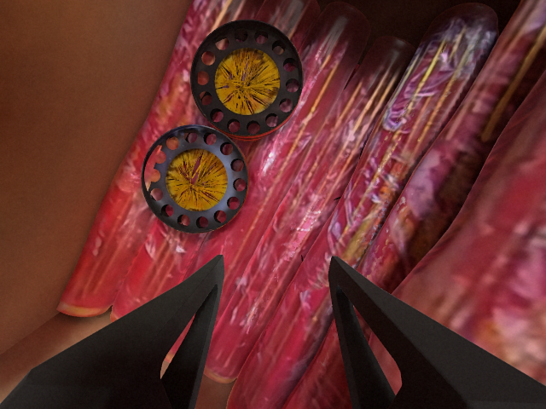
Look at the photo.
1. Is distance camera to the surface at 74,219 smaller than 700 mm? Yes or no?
Yes
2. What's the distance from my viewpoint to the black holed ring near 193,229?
341 mm
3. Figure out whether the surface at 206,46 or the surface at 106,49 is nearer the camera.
The surface at 106,49
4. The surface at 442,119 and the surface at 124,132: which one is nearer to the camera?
The surface at 442,119
